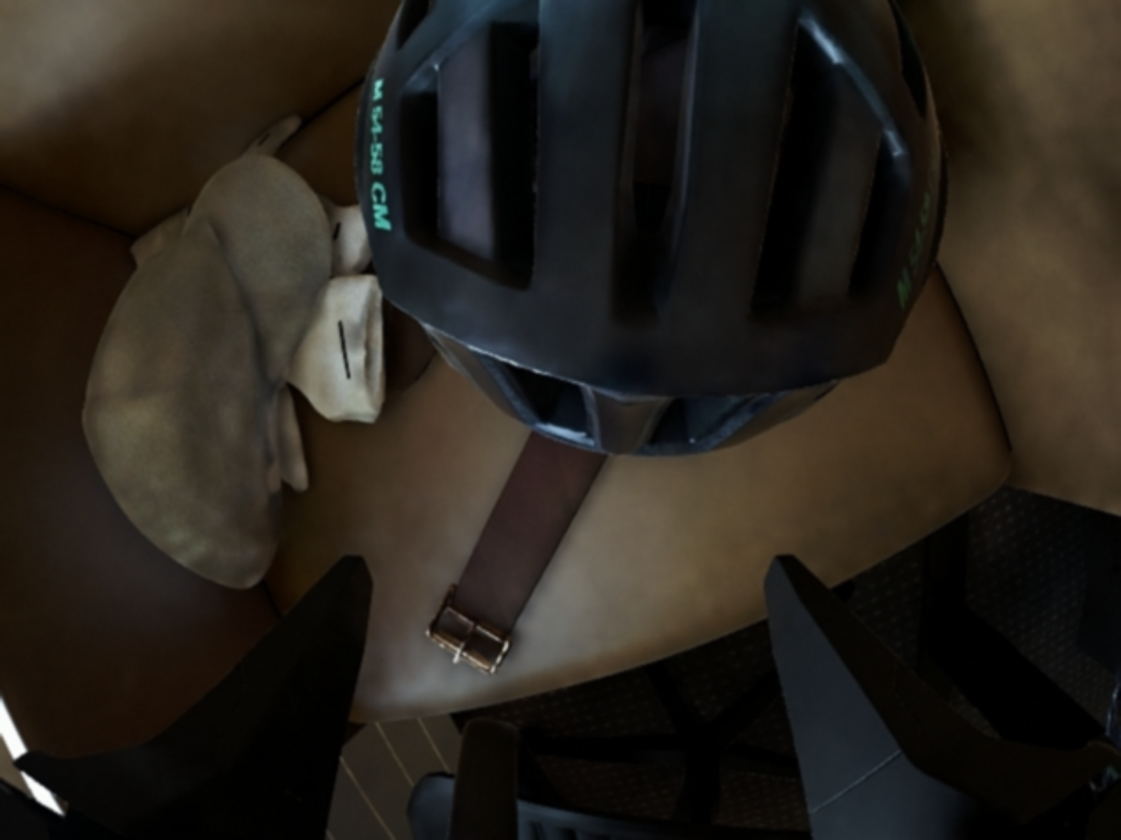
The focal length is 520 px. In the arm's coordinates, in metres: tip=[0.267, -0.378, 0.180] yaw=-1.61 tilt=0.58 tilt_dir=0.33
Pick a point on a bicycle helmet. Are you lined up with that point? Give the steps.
Bicycle helmet: pixel (801, 301)
Spot straight below the gripper: (636, 466)
Gap right in the image ≈ 0.052 m
Gap up in the image ≈ 0.061 m
Image right, in the arm's axes = (cos(yaw), sin(yaw)) = (cos(-1.61), sin(-1.61)) = (-0.039, -0.999)
Image up, in the arm's axes = (-sin(yaw), cos(yaw)) = (0.999, -0.039)
Move = gap right · image right + gap up · image up = 0.052 · (-0.039, -0.999) + 0.061 · (0.999, -0.039) = (0.059, -0.054) m
Goal = tip + move = (0.267, -0.378) + (0.059, -0.054) = (0.326, -0.432) m
Distance to move = √(0.059² + (-0.054)²) = 0.080 m
Lined up (within 0.02 m)? 0.080 ≥ 0.02, so no
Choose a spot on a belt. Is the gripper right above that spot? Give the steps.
Belt: pixel (519, 511)
Spot straight below the gripper: (636, 466)
Gap right in the image ≈ -0.061 m
Gap up in the image ≈ -0.026 m
Image right, in the arm's axes = (cos(yaw), sin(yaw)) = (cos(-1.61), sin(-1.61)) = (-0.039, -0.999)
Image up, in the arm's axes = (-sin(yaw), cos(yaw)) = (0.999, -0.039)
Move = gap right · image right + gap up · image up = -0.061 · (-0.039, -0.999) + (-0.026) · (0.999, -0.039) = (-0.024, 0.062) m
Goal = tip + move = (0.267, -0.378) + (-0.024, 0.062) = (0.243, -0.316) m
Distance to move = √((-0.024)² + 0.062²) = 0.066 m
Lined up (within 0.02 m)? 0.066 ≥ 0.02, so no
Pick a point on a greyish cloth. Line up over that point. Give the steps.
Greyish cloth: pixel (291, 443)
Spot straight below the gripper: (636, 466)
Gap right in the image ≈ -0.222 m
Gap up in the image ≈ 0.005 m
Image right, in the arm's axes = (cos(yaw), sin(yaw)) = (cos(-1.61), sin(-1.61)) = (-0.039, -0.999)
Image up, in the arm's axes = (-sin(yaw), cos(yaw)) = (0.999, -0.039)
Move = gap right · image right + gap up · image up = -0.222 · (-0.039, -0.999) + 0.005 · (0.999, -0.039) = (0.014, 0.222) m
Goal = tip + move = (0.267, -0.378) + (0.014, 0.222) = (0.281, -0.156) m
Distance to move = √(0.014² + 0.222²) = 0.222 m
Lined up before moving (within 0.02 m)? 0.222 ≥ 0.02, so no
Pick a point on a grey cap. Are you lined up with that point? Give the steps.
Grey cap: pixel (197, 466)
Spot straight below the gripper: (636, 466)
Gap right in the image ≈ -0.226 m
Gap up in the image ≈ -0.001 m
Image right, in the arm's axes = (cos(yaw), sin(yaw)) = (cos(-1.61), sin(-1.61)) = (-0.039, -0.999)
Image up, in the arm's axes = (-sin(yaw), cos(yaw)) = (0.999, -0.039)
Move = gap right · image right + gap up · image up = -0.226 · (-0.039, -0.999) + (-0.001) · (0.999, -0.039) = (0.008, 0.226) m
Goal = tip + move = (0.267, -0.378) + (0.008, 0.226) = (0.275, -0.152) m
Distance to move = √(0.008² + 0.226²) = 0.226 m
Lined up (within 0.02 m)? 0.226 ≥ 0.02, so no
